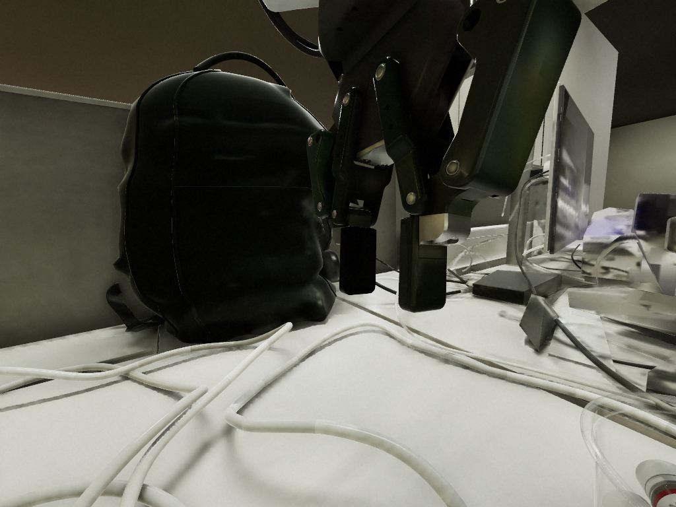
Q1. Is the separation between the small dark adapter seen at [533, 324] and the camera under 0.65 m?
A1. yes

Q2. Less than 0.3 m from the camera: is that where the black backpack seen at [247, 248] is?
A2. no

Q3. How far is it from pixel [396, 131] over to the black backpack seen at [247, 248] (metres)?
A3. 0.351 m

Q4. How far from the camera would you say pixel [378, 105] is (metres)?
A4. 0.112 m

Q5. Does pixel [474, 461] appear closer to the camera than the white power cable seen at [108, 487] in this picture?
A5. no

